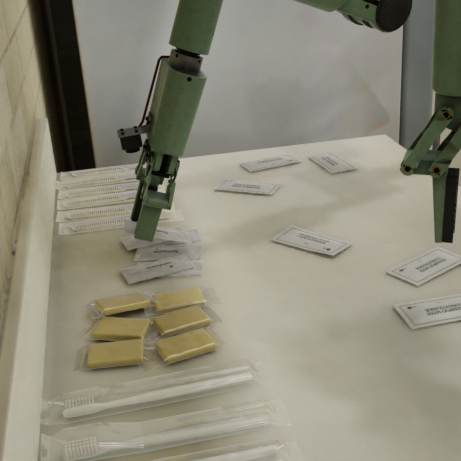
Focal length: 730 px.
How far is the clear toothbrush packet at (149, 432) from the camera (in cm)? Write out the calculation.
Real span ≈ 20.4 cm
Edges: (40, 450), (286, 410)
Span in pixels = sqrt((286 - 40)^2 + (450 - 410)^2) = 249 px
Depth = focal length * real span / span in pixels = 730 * 20.4 / 249 = 59.8 cm
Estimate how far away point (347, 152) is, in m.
1.24
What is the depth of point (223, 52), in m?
1.41
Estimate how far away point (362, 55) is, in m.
1.47
